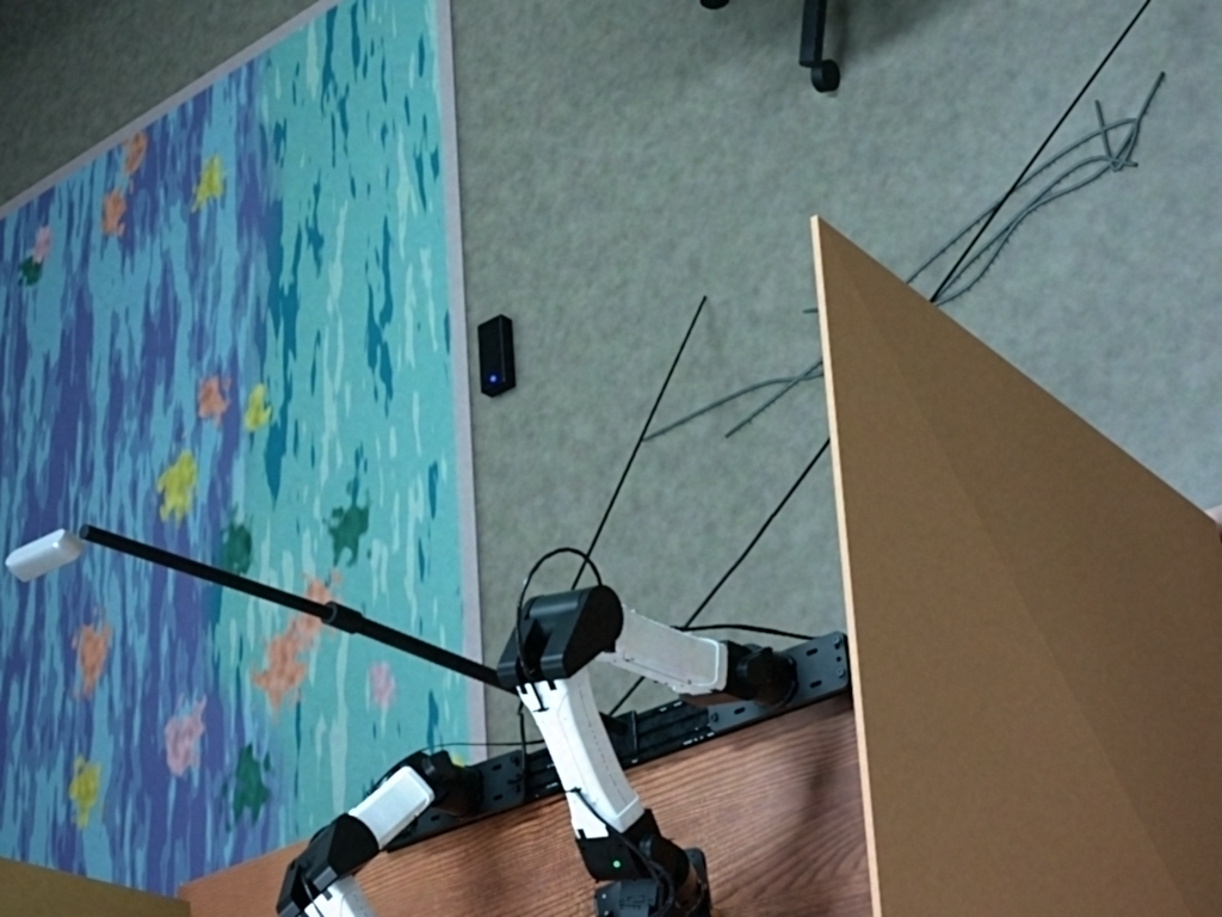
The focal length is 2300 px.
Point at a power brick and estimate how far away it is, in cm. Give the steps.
Position in the image: (498, 377)
Edge pixels: (494, 316), (498, 395)
Size in the image = sqrt((498 - 494)**2 + (395 - 316)**2) = 79 px
Physical size ~ 15.5 cm
Depth = focal length * physical size / size in the image = 2300 * 15.5 / 79 = 451.3 cm
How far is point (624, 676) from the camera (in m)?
3.895
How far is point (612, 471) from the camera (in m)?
4.068
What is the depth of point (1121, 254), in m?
3.513
